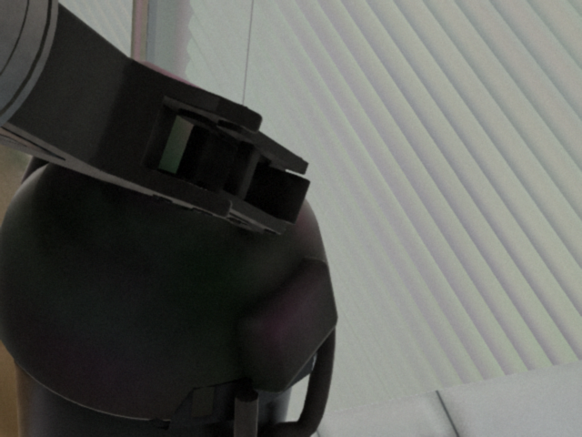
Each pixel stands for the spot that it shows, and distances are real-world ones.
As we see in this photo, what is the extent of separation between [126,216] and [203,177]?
0.055m

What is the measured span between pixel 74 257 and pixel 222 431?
65 mm

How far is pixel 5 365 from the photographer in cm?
171.4

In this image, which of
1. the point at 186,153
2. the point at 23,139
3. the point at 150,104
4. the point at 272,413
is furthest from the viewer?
the point at 272,413

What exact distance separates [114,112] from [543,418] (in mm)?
367

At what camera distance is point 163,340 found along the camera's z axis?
1.401ft

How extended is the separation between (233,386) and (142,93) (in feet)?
0.347

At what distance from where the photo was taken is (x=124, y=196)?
44.2 cm

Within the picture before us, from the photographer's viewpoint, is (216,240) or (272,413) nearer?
(216,240)

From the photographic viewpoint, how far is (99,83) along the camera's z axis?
34.1 centimetres

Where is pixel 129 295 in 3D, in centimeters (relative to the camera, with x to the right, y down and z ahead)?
(-4.0, 1.9, 42.7)

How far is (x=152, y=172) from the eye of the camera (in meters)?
0.361

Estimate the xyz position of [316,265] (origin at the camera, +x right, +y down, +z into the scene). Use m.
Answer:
(0.007, 0.012, 0.446)

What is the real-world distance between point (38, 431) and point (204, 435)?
49mm

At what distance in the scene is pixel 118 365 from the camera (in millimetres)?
430

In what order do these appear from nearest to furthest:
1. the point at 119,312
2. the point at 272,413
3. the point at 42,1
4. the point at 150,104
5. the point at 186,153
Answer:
the point at 42,1, the point at 150,104, the point at 186,153, the point at 119,312, the point at 272,413

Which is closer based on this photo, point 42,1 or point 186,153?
point 42,1

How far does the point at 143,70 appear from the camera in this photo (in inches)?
14.05

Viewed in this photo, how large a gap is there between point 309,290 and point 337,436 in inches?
9.06

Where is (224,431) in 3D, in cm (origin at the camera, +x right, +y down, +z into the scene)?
(-1.8, 5.6, 45.8)

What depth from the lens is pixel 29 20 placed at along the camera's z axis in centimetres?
28.1

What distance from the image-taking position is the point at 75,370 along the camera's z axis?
1.424 feet

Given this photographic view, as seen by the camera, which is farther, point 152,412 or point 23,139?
point 152,412
